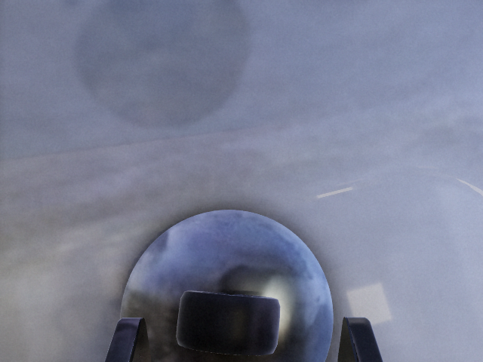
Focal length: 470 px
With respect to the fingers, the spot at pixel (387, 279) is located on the right.
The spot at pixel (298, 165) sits 7.3 centimetres from the gripper's fingertips.
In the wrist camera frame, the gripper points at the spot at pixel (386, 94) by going up.
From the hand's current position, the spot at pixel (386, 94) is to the right.
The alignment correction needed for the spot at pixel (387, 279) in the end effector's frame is 5.6 centimetres to the right and 1.7 centimetres down.
